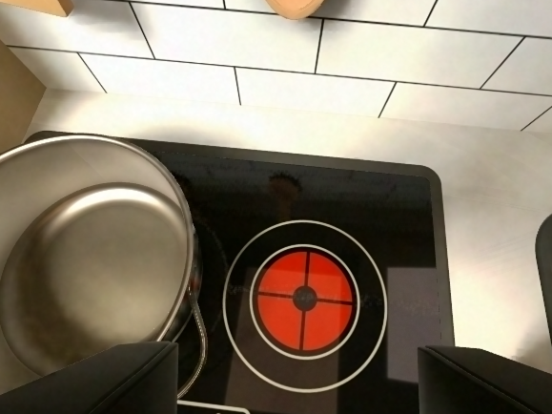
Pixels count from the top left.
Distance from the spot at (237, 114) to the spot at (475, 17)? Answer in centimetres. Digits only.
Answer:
14.4
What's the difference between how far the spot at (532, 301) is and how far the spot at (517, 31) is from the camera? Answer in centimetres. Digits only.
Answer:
3.0
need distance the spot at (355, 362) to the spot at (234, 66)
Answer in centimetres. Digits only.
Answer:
18.1
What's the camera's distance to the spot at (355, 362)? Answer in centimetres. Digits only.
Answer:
16.4
